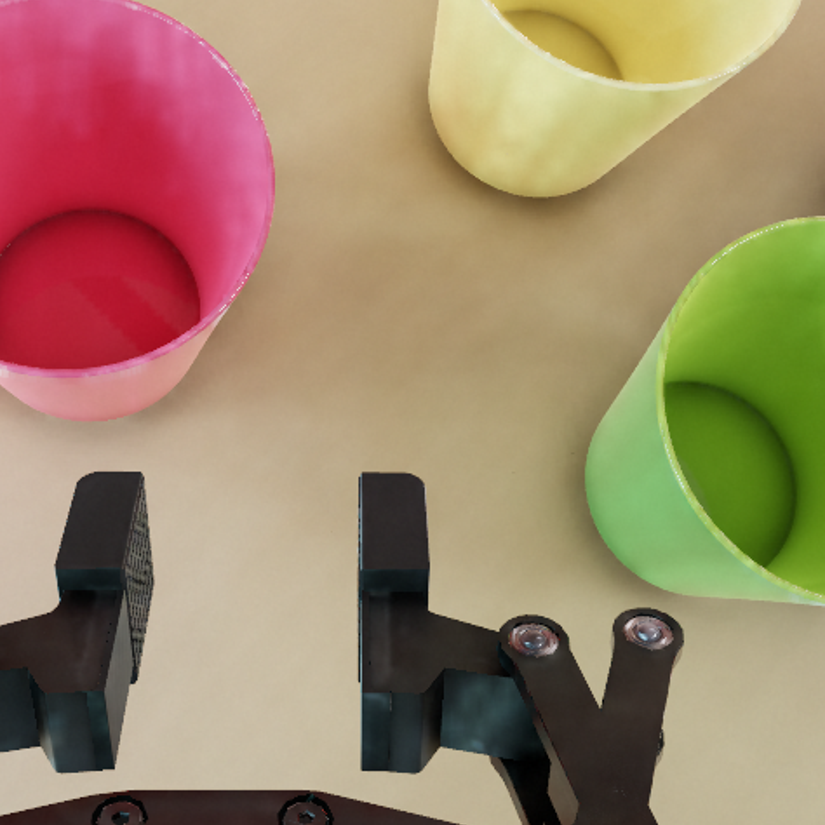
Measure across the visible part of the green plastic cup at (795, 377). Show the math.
Real size ≈ 7.4 cm
Edges: (795, 219), (795, 603)
Size in pixels = 603 - 219 = 384 px
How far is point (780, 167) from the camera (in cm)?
35.5
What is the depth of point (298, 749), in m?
0.303
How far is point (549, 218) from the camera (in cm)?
34.3
